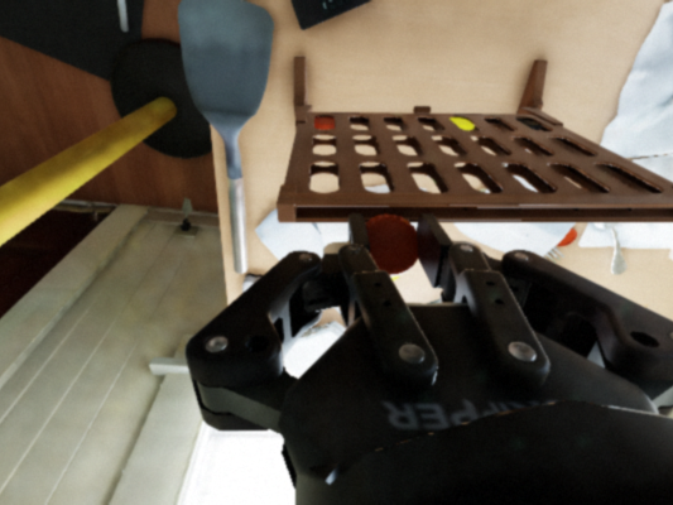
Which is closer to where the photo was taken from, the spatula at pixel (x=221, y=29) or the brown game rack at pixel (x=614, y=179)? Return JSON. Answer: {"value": "brown game rack"}
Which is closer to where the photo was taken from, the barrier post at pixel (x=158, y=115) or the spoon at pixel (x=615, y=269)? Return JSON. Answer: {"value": "spoon"}
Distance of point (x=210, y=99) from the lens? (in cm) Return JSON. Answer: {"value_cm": 34.6}
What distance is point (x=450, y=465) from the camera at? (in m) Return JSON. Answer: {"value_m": 0.038}
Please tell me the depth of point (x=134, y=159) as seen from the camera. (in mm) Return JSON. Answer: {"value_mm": 1171}
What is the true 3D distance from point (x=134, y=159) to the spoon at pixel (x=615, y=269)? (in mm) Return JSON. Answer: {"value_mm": 1385}
